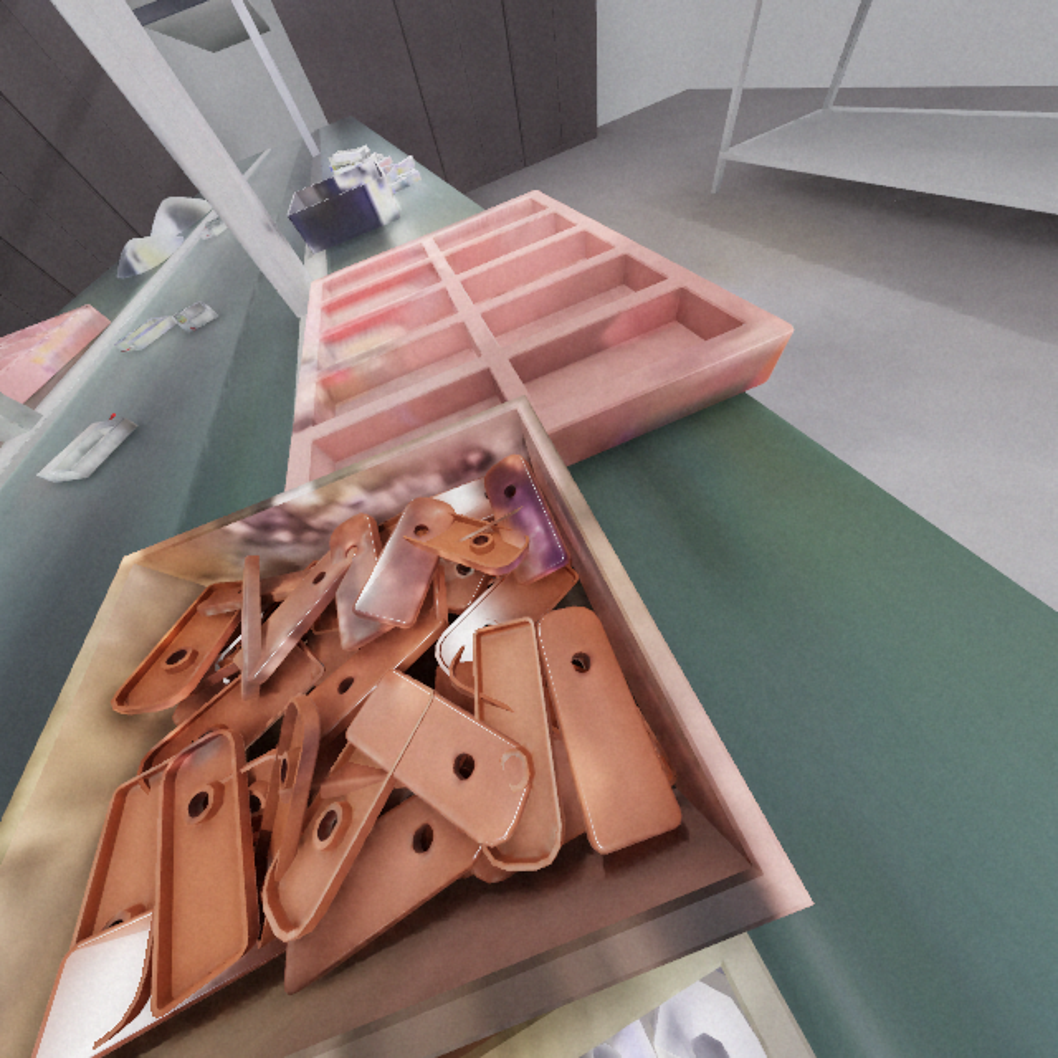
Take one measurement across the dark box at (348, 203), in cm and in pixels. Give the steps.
True size ≈ 19.2 cm
Endpoints: (294, 227), (389, 187)
Apparent size = √((389 - 294)² + (227 - 187)²) = 103 px
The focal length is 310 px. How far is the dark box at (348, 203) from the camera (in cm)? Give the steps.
Distance = focal length × true size / apparent size = 310 × 19.2 / 103 = 57.8 cm
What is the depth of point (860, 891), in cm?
9.6
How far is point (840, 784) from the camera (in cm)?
10.8
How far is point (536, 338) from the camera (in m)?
0.227
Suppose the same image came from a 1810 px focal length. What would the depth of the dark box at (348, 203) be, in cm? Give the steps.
Distance = focal length × true size / apparent size = 1810 × 19.2 / 103 = 337.4 cm
